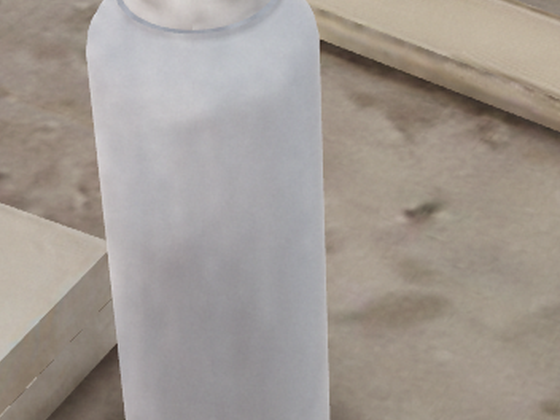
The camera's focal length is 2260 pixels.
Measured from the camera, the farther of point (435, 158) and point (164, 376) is point (435, 158).
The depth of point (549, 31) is 74.2 cm.
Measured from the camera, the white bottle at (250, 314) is 55.0 cm away.
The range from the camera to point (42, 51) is 76.6 cm.
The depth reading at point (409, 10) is 75.4 cm.
